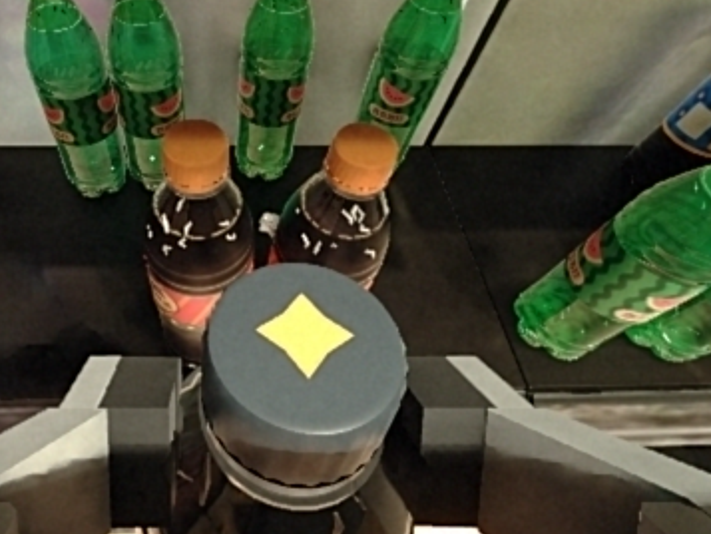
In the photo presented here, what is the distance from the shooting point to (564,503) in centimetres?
6.7

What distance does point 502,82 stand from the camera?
515 millimetres

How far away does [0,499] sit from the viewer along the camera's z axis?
0.138 feet

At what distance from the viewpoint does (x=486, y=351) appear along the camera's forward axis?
17.98 inches

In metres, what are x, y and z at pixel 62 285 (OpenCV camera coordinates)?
(-0.269, 0.016, 0.362)

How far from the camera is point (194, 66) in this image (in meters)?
0.394

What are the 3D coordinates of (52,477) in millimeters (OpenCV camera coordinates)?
(-35, 24, 48)

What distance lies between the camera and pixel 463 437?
0.235ft

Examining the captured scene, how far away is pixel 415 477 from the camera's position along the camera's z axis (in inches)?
2.88

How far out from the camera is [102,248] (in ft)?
1.281

